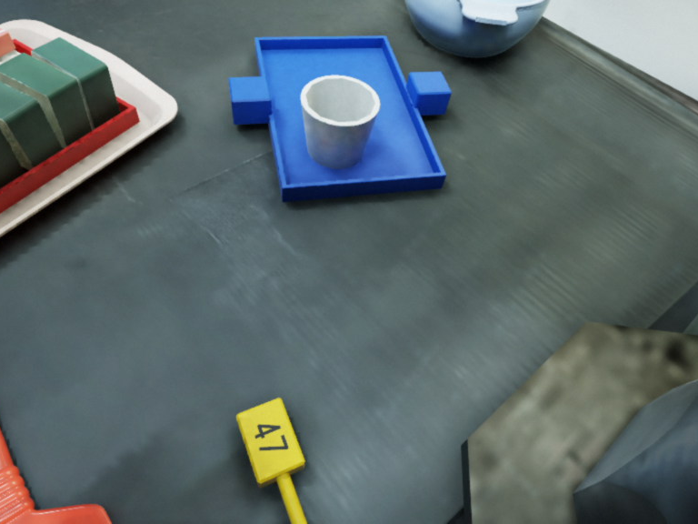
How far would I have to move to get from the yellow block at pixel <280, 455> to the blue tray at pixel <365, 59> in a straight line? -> Approximately 294 mm
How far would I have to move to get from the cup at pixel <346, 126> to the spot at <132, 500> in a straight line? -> Approximately 203 mm
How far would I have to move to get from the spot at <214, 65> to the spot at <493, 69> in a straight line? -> Approximately 215 mm
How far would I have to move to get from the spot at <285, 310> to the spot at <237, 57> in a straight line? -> Approximately 216 mm
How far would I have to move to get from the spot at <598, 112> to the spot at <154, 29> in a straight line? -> Approximately 342 mm
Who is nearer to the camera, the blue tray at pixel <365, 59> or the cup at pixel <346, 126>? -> The cup
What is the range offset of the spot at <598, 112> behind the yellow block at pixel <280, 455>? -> Approximately 176 mm
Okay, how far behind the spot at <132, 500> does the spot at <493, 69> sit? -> Approximately 199 mm
